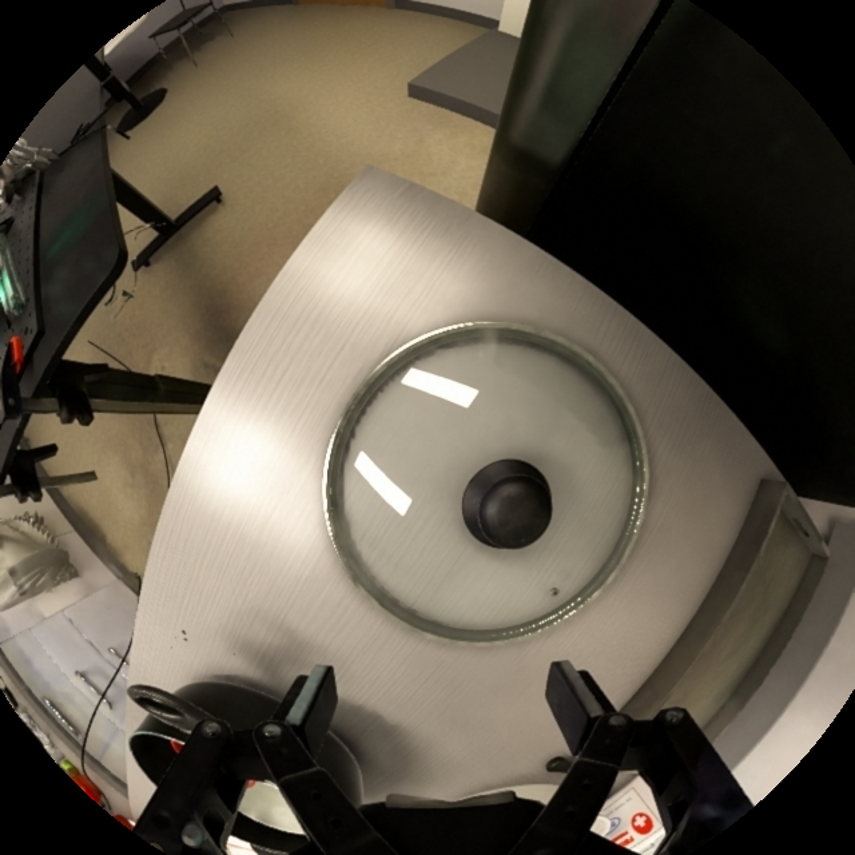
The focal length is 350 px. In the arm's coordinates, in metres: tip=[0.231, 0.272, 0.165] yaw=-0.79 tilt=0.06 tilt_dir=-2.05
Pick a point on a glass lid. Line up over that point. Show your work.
Glass lid: pixel (477, 481)
Going straight down, the gripper lands at: (433, 576)
Offset right in the picture ~ 0.027 m
Offset up in the picture ~ 0.067 m
Picture right, in the arm's axes = (cos(yaw), sin(yaw)) = (cos(-0.79), sin(-0.79)) = (0.704, -0.710)
Picture up, in the arm's axes = (-sin(yaw), cos(yaw)) = (0.710, 0.704)
Move = offset right * picture right + offset up * picture up = 0.027 * (0.704, -0.710) + 0.067 * (0.710, 0.704) = (0.067, 0.028) m
Target = tip + move = (0.231, 0.272) + (0.067, 0.028) = (0.298, 0.300) m
Length of the move = sqrt(0.067**2 + 0.028**2) = 0.073 m
Lined up already (within 0.02 m)? 0.073 >= 0.02, so no
